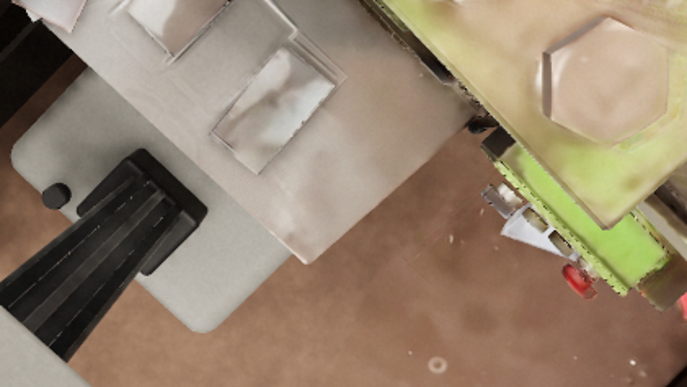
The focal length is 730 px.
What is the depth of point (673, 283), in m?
0.693
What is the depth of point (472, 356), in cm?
147.8
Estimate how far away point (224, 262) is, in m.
1.249
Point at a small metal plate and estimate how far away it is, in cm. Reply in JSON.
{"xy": [59, 2], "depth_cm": 67.9}
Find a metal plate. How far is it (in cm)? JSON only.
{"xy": [304, 85], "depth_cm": 68.7}
